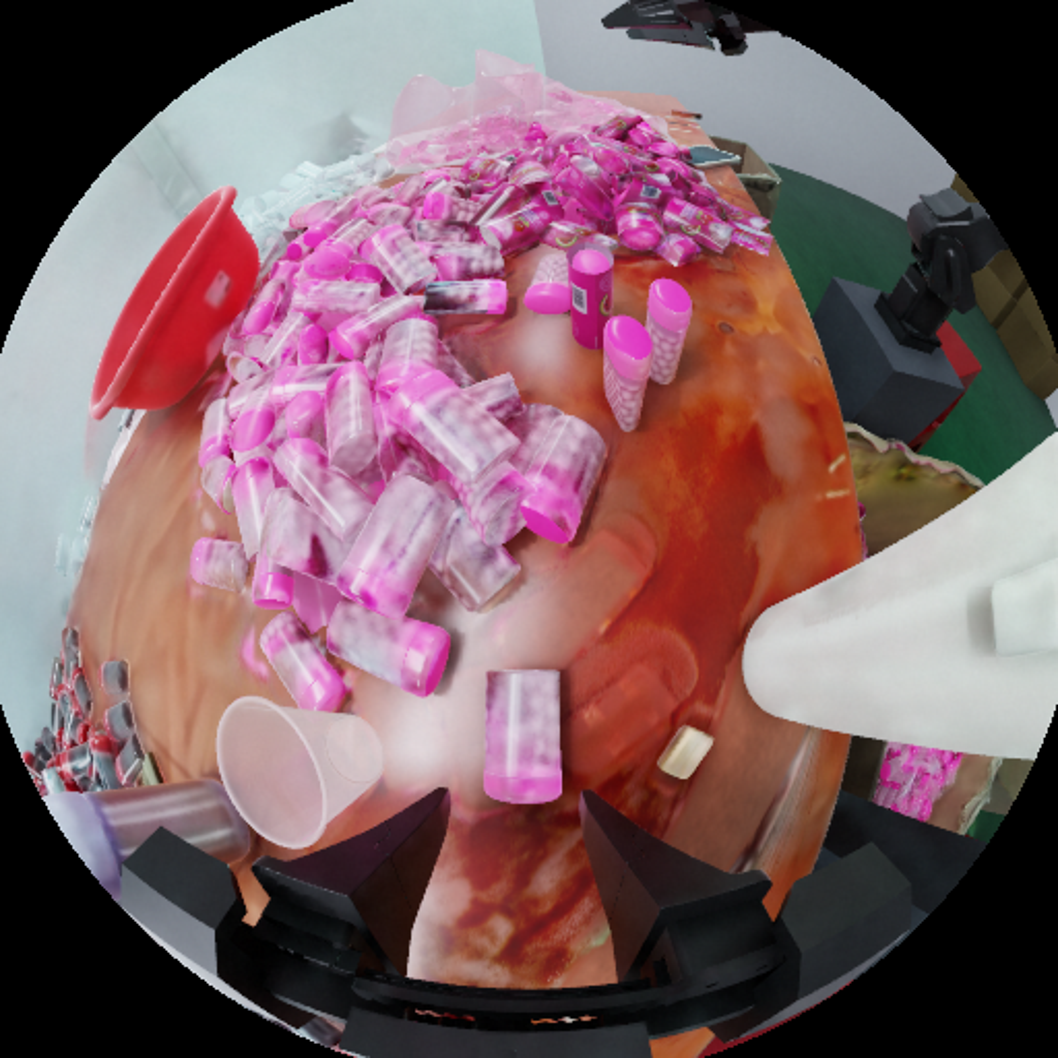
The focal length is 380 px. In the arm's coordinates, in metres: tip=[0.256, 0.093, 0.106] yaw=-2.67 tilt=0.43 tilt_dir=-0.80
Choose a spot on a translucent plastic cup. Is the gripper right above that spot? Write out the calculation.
Translucent plastic cup: pixel (298, 749)
Where the gripper would land: (525, 775)
Offset right in the image ≈ -0.128 m
Offset up in the image ≈ -0.007 m (as if seen from straight overhead; perspective puts the point's pixel above the landing spot)
Image right, in the arm's axes = (cos(yaw), sin(yaw)) = (cos(-2.67), sin(-2.67)) = (-0.891, -0.454)
Image up, in the arm's axes = (-sin(yaw), cos(yaw)) = (0.454, -0.891)
Move = offset right × image right + offset up × image up = -0.128 × (-0.891, -0.454) + (-0.007) × (0.454, -0.891) = (0.111, 0.064) m
Target = tip + move = (0.256, 0.093) + (0.111, 0.064) = (0.367, 0.157) m
Distance to move = √(0.111² + 0.064²) = 0.128 m
Lined up (within 0.02 m)? 0.128 ≥ 0.02, so no
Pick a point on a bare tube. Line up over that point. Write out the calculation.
Bare tube: pixel (629, 372)
Where the gripper would land: (525, 775)
Offset right in the image ≈ 0.053 m
Offset up in the image ≈ 0.182 m
Image right, in the arm's axes = (cos(yaw), sin(yaw)) = (cos(-2.67), sin(-2.67)) = (-0.891, -0.454)
Image up, in the arm's axes = (-sin(yaw), cos(yaw)) = (0.454, -0.891)
Move = offset right × image right + offset up × image up = 0.053 × (-0.891, -0.454) + 0.182 × (0.454, -0.891) = (0.035, -0.186) m
Target = tip + move = (0.256, 0.093) + (0.035, -0.186) = (0.291, -0.093) m
Distance to move = √(0.035² + (-0.186)²) = 0.189 m
Lined up to begin with (within 0.02 m)? 0.189 ≥ 0.02, so no
